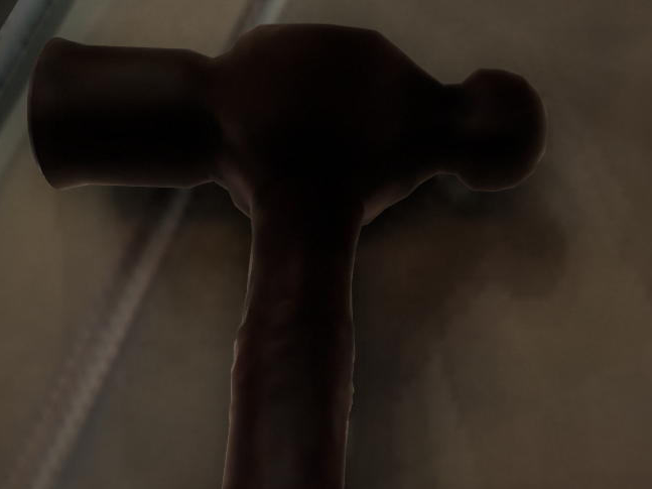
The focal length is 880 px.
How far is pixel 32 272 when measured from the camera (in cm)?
22.2

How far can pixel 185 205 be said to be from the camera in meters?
0.226

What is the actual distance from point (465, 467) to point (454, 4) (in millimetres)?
125

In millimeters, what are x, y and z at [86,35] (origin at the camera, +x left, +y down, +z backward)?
(65, -57, -246)

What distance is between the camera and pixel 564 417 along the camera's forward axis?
20.0cm

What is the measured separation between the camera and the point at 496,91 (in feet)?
0.623

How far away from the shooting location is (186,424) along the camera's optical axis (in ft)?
0.676

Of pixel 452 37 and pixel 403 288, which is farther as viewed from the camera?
pixel 452 37

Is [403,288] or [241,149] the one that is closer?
[241,149]

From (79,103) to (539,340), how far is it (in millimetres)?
117

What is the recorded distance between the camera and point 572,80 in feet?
0.760

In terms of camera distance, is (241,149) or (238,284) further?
(238,284)

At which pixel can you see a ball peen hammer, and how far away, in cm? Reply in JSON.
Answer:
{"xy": [335, 153], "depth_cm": 18.3}

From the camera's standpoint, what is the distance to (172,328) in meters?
0.215

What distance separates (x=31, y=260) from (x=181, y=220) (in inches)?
1.49

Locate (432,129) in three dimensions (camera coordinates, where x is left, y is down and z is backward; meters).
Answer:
(-0.023, -0.025, -0.191)

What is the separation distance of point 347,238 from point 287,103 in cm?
3.2

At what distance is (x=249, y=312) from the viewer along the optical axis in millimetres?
172
